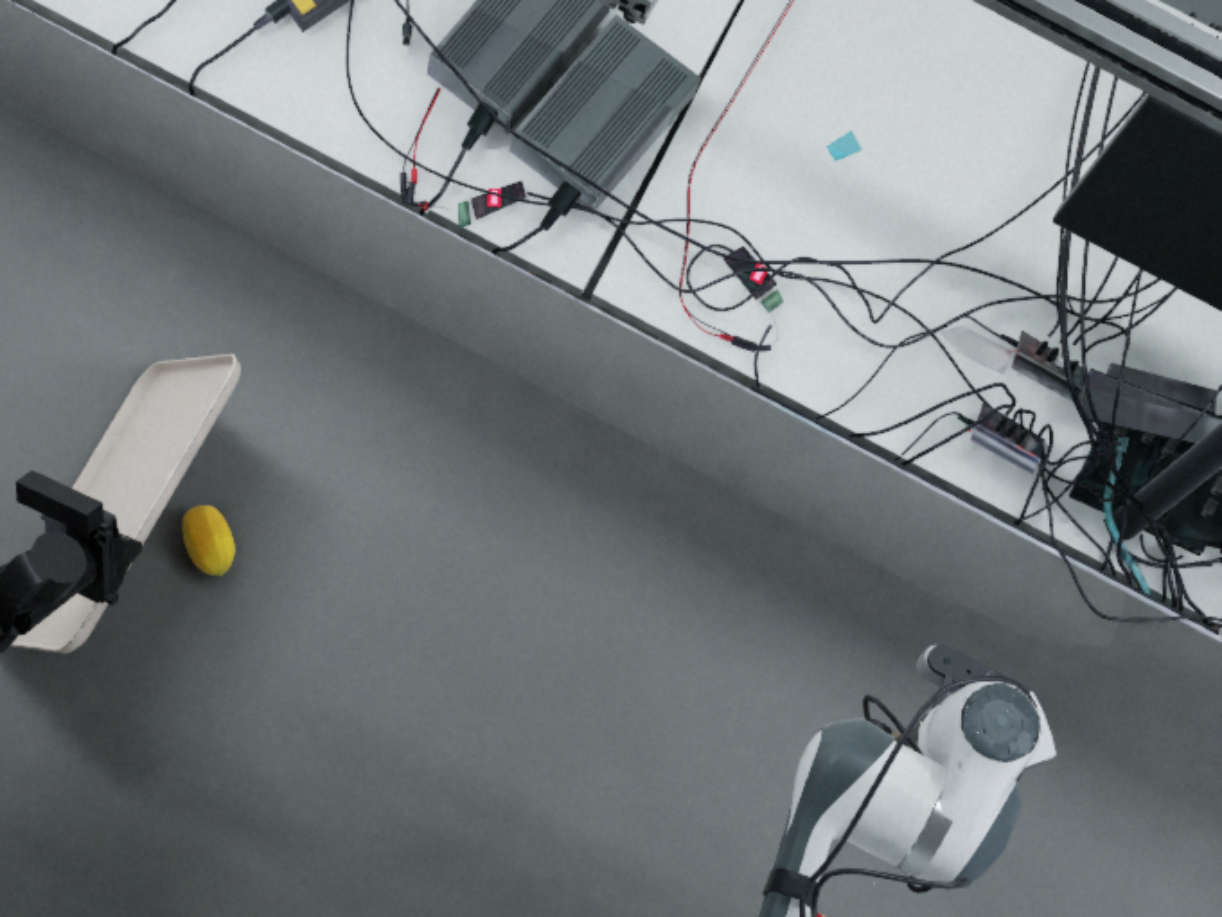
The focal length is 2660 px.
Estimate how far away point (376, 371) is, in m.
3.114
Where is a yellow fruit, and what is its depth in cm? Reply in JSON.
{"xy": [214, 534], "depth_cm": 299.6}
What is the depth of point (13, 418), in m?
3.060
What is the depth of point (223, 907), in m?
2.962
